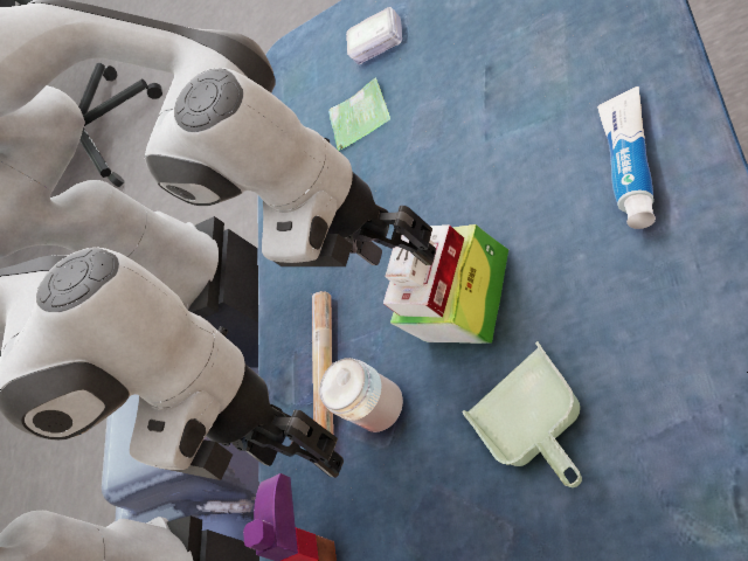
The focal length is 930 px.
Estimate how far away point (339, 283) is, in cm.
133.1
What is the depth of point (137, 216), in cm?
138.2
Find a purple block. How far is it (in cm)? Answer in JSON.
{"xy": [276, 494], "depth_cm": 109.0}
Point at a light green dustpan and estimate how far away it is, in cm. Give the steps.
Location: (501, 418)
Opposite edges: (495, 458), (577, 399)
Size in the image = sqrt((577 - 495)^2 + (458 - 399)^2) = 101 px
Actual size ≈ 11.2 cm
Distance from the camera = focal length * actual size / size in the image = 930 * 11.2 / 101 = 103.1 cm
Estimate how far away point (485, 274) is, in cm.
113.8
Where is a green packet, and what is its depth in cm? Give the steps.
Location: (346, 130)
Opposite edges: (333, 130), (383, 98)
Size in the image = sqrt((383 - 333)^2 + (130 - 98)^2) = 59 px
Actual size ≈ 9.8 cm
Distance from the camera = focal length * actual size / size in the image = 930 * 9.8 / 59 = 154.5 cm
